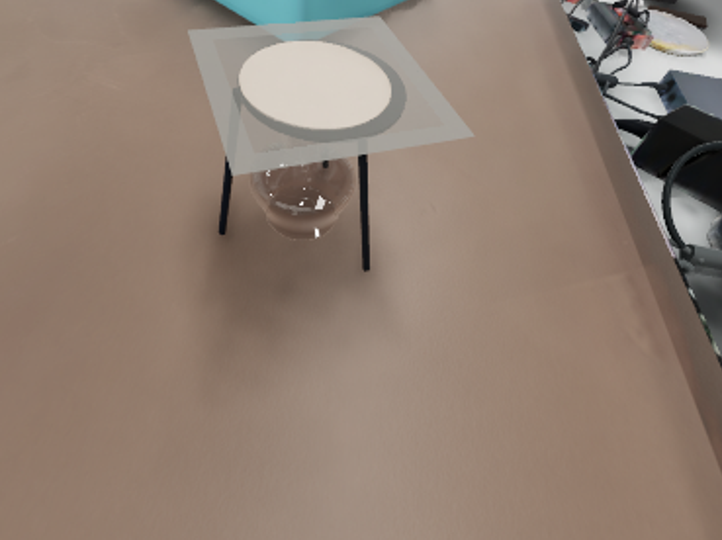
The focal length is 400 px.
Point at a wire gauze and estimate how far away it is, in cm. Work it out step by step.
Position in the image: (327, 100)
Edge pixels: (209, 103), (422, 68)
Size in the image = sqrt((422 - 209)**2 + (103 - 68)**2) = 216 px
True size ~ 12.5 cm
Distance = focal length * true size / size in the image = 400 * 12.5 / 216 = 23.1 cm
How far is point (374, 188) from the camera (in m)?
0.357
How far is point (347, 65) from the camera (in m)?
0.237
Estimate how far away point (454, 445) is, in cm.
24.1
